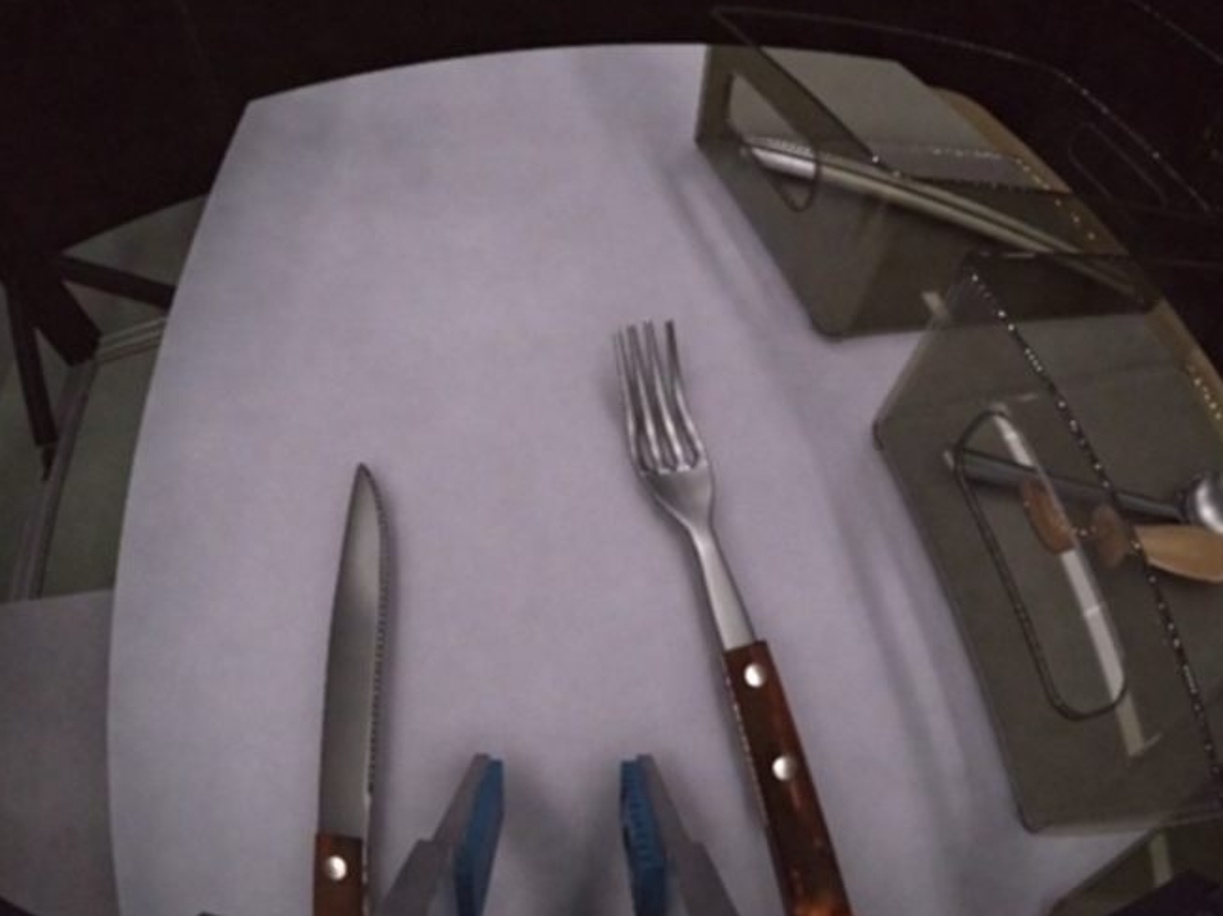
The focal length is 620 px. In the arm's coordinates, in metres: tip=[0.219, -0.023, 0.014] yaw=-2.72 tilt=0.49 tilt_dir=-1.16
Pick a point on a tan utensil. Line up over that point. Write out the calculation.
Tan utensil: at (1212, 560)
Going straight down, the gripper lands at: (563, 789)
Gap right in the picture ~ 0.251 m
Gap up in the picture ~ 0.040 m
Picture right, in the arm's axes = (cos(yaw), sin(yaw)) = (cos(-2.72), sin(-2.72)) = (-0.912, -0.409)
Picture up, in the arm's axes = (-sin(yaw), cos(yaw)) = (0.409, -0.912)
Move = gap right * picture right + gap up * picture up = 0.251 * (-0.912, -0.409) + 0.040 * (0.409, -0.912) = (-0.213, -0.139) m
Target = tip + move = (0.219, -0.023) + (-0.213, -0.139) = (0.006, -0.162) m
Distance to move = sqrt((-0.213)**2 + (-0.139)**2) = 0.254 m
Lined up before moving (within 0.02 m)? 0.254 >= 0.02, so no
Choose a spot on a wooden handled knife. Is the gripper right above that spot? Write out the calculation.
Wooden handled knife: at (349, 743)
Going straight down, the gripper lands at: (563, 789)
Gap right in the picture ~ -0.055 m
Gap up in the picture ~ 0.008 m
Picture right, in the arm's axes = (cos(yaw), sin(yaw)) = (cos(-2.72), sin(-2.72)) = (-0.912, -0.409)
Picture up, in the arm's axes = (-sin(yaw), cos(yaw)) = (0.409, -0.912)
Move = gap right * picture right + gap up * picture up = -0.055 * (-0.912, -0.409) + 0.008 * (0.409, -0.912) = (0.053, 0.015) m
Target = tip + move = (0.219, -0.023) + (0.053, 0.015) = (0.272, -0.008) m
Distance to move = sqrt(0.053**2 + 0.015**2) = 0.055 m
Lined up (within 0.02 m)? 0.055 >= 0.02, so no
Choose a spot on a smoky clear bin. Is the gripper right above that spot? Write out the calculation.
Smoky clear bin: at (905, 227)
Going straight down, the gripper lands at: (563, 789)
Gap right in the picture ~ 0.108 m
Gap up in the picture ~ 0.147 m
Picture right, in the arm's axes = (cos(yaw), sin(yaw)) = (cos(-2.72), sin(-2.72)) = (-0.912, -0.409)
Picture up, in the arm's axes = (-sin(yaw), cos(yaw)) = (0.409, -0.912)
Move = gap right * picture right + gap up * picture up = 0.108 * (-0.912, -0.409) + 0.147 * (0.409, -0.912) = (-0.038, -0.178) m
Target = tip + move = (0.219, -0.023) + (-0.038, -0.178) = (0.181, -0.201) m
Distance to move = sqrt((-0.038)**2 + (-0.178)**2) = 0.182 m
Lined up (within 0.02 m)? 0.182 >= 0.02, so no
